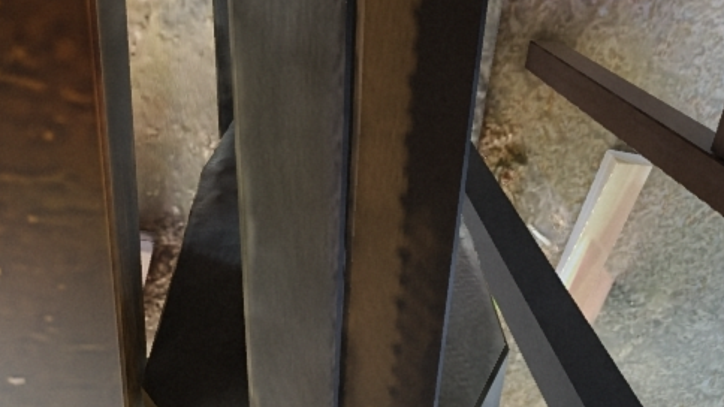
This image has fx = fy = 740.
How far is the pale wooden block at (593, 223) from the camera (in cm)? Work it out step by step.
True size ≈ 6.7 cm
Opposite edges: (578, 216), (618, 236)
Size in the image = √((618 - 578)² + (236 - 216)²) = 45 px
Depth = focal length × true size / size in the image = 740 × 6.7 / 45 = 110.2 cm
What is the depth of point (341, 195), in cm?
11.5
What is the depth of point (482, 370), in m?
0.19
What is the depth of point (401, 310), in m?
0.13
